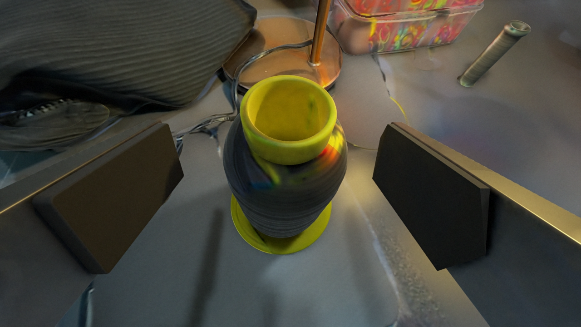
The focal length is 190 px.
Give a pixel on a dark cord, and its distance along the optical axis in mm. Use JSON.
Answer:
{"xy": [190, 129], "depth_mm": 156}

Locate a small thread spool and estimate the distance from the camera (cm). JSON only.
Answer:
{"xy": [477, 66], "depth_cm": 19.5}

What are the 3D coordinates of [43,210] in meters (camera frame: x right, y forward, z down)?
(-0.043, 0.034, 0.008)

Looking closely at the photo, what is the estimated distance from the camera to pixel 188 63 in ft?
0.559

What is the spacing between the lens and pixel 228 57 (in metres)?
0.197

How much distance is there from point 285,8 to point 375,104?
0.197 metres

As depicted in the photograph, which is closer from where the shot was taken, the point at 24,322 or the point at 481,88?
the point at 24,322

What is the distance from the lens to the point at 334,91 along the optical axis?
199 mm

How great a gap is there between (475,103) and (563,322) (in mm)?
245

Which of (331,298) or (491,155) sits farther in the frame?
(491,155)

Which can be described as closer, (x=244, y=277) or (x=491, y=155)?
(x=244, y=277)

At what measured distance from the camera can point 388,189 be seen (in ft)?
0.230

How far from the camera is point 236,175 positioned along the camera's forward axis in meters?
0.067

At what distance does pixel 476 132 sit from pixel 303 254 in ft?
0.646

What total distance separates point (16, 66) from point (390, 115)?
0.260 m

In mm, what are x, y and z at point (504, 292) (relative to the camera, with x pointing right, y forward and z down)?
(39, 36, 24)

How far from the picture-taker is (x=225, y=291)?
118mm

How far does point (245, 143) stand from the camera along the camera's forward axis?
6.5 centimetres

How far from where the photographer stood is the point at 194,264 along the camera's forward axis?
0.405 feet
